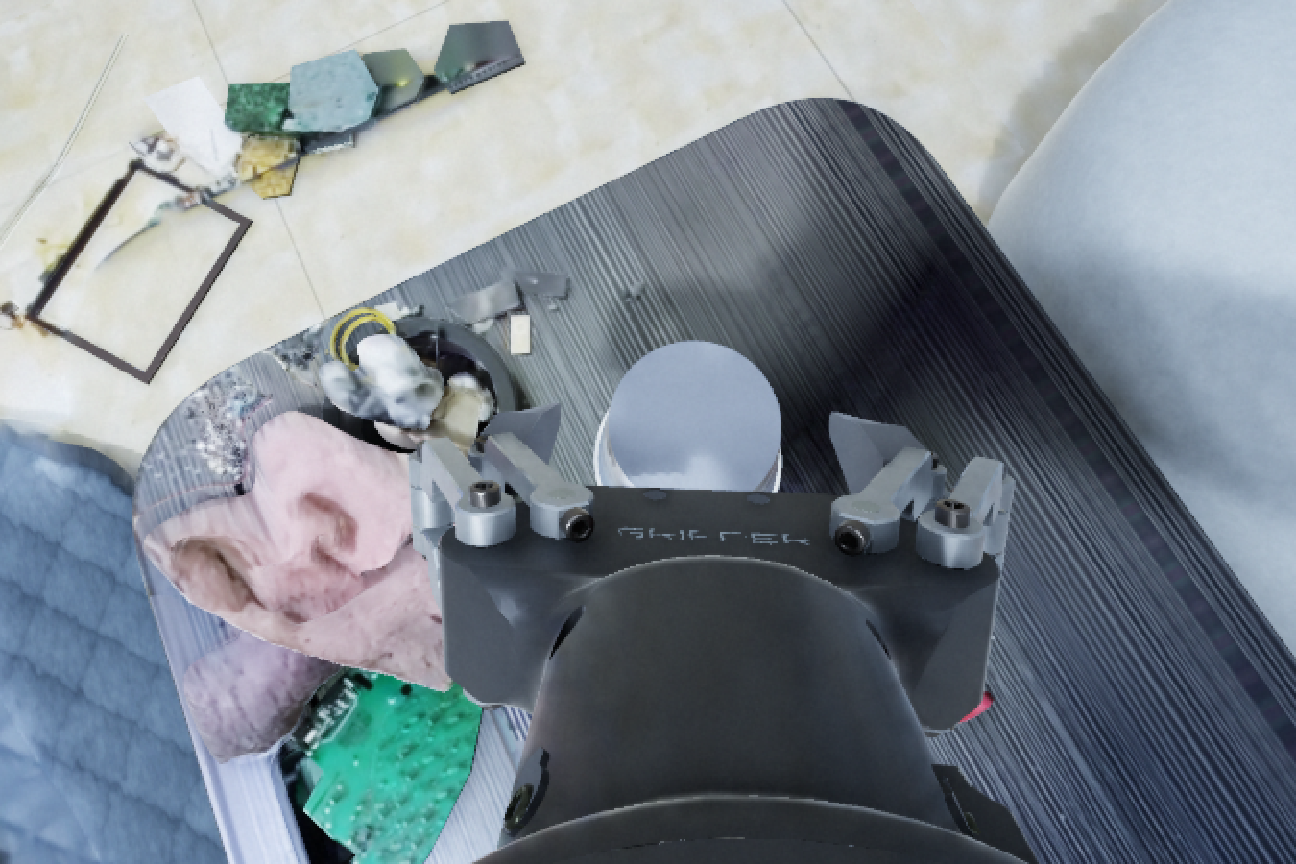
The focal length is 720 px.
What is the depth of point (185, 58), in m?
0.691
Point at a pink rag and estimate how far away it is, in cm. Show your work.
Location: (356, 578)
Edge pixels: (256, 432), (325, 681)
Apparent span = √((325 − 256)² + (681 − 432)²) = 258 px
Actual span ≈ 10.6 cm
Distance from the camera = focal length × actual span ÷ apparent span = 720 × 10.6 ÷ 258 = 29.6 cm
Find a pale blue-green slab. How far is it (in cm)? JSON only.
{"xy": [313, 100], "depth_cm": 65.6}
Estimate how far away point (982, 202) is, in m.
0.607
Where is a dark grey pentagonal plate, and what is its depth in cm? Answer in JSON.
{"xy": [461, 56], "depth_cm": 66.9}
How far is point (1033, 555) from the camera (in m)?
0.287
